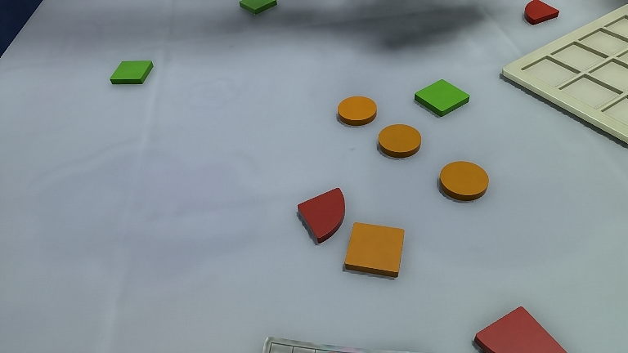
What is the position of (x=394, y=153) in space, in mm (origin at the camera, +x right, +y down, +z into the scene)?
(47, -14, 267)

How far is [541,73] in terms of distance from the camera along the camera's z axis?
0.31 meters

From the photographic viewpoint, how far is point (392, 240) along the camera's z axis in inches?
8.79

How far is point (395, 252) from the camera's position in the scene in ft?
0.72

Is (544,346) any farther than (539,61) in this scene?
No

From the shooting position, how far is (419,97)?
0.986 ft

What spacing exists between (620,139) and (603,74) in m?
0.06

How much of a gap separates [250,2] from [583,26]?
276 mm

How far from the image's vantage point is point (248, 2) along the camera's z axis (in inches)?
16.58

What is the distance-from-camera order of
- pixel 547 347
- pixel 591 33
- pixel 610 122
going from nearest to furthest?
1. pixel 547 347
2. pixel 610 122
3. pixel 591 33

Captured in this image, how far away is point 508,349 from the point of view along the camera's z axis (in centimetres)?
18.2

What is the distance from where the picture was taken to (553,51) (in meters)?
0.32

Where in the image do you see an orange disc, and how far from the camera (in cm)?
(408, 145), 26.9 cm

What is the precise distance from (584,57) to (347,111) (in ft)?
0.57

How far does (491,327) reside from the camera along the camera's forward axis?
0.19m

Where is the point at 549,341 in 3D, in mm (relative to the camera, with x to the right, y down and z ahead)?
(94, 66, 183)

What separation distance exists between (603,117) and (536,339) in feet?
0.51

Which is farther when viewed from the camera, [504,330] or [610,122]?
[610,122]

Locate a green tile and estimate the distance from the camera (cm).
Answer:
[442,105], 29.2 cm
